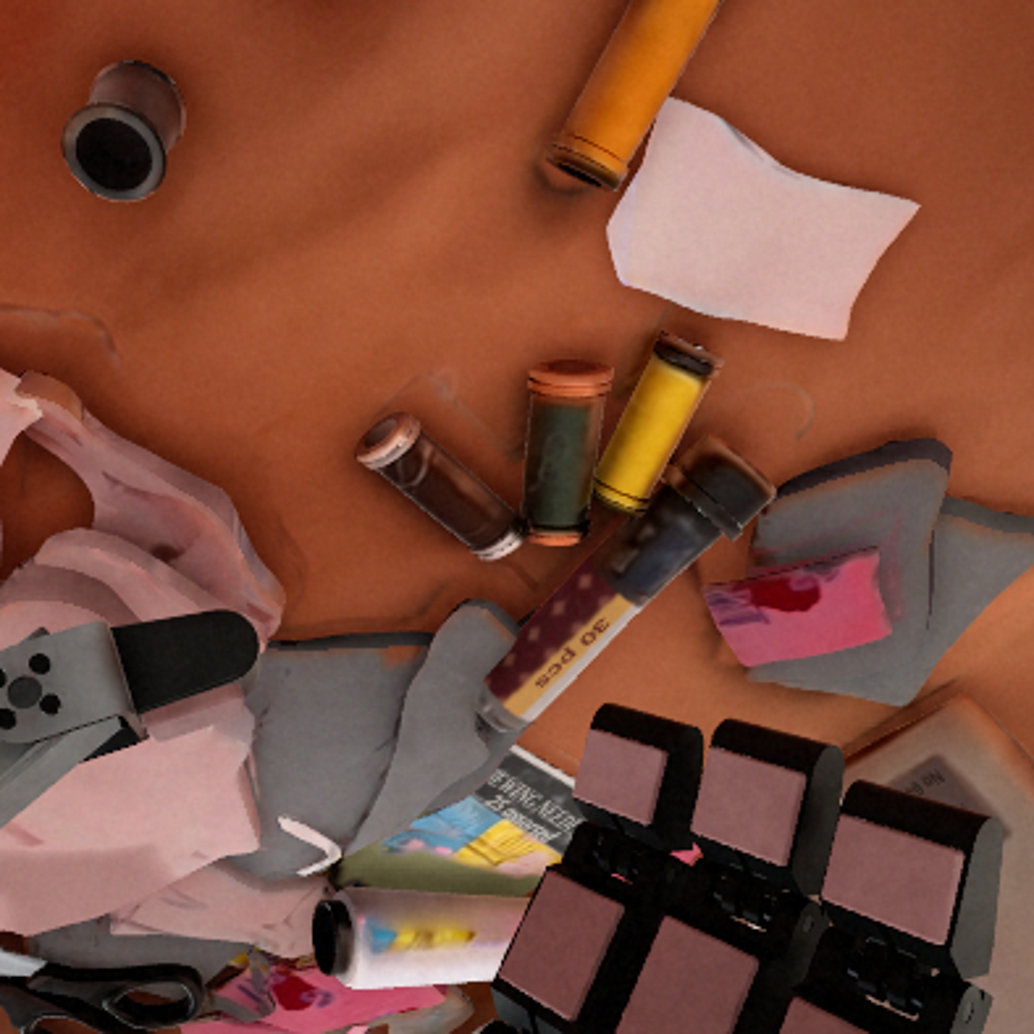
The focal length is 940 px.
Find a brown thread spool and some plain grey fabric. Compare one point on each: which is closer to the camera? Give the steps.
Brown thread spool: at (405, 457), depth ≈ 27.5 cm
Plain grey fabric: at (988, 552), depth ≈ 33.6 cm
Compare the depths: 27.5 < 33.6
Answer: brown thread spool
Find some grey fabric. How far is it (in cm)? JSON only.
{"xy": [867, 615], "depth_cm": 32.4}
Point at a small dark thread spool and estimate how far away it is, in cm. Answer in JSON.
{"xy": [103, 143], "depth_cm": 20.4}
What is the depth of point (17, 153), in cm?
22.8
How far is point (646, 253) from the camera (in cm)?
26.3
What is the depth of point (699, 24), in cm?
22.0
